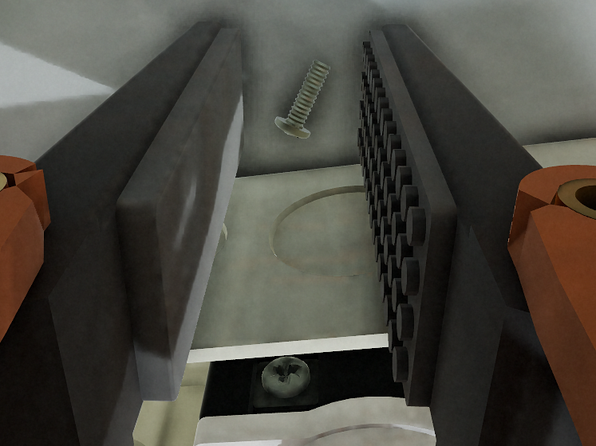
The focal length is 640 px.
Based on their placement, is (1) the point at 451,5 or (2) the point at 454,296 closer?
(2) the point at 454,296

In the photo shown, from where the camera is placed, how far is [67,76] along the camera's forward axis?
115mm

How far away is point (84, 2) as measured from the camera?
4.23 inches

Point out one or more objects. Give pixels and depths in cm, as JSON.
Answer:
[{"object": "metal screw", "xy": [306, 91], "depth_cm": 11.2}]

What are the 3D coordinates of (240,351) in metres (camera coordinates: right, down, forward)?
(-0.008, 0.017, 0.084)

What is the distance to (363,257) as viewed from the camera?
0.320 feet

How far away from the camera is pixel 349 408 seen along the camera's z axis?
88mm

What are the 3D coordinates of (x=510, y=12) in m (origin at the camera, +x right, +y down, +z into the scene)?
(0.035, -0.035, 0.106)

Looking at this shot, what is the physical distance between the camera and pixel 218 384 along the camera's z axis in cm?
9.7

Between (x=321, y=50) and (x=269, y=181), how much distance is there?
0.03 m

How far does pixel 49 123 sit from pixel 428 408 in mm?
85

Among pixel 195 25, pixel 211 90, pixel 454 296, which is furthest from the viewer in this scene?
pixel 195 25

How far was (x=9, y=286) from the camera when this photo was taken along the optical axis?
0.03 metres

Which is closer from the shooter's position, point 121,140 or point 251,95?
point 121,140

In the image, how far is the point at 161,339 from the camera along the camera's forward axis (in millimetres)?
53

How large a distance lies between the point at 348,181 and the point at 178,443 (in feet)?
0.24

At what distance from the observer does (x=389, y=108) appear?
72 mm

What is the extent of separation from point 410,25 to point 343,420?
6.5cm
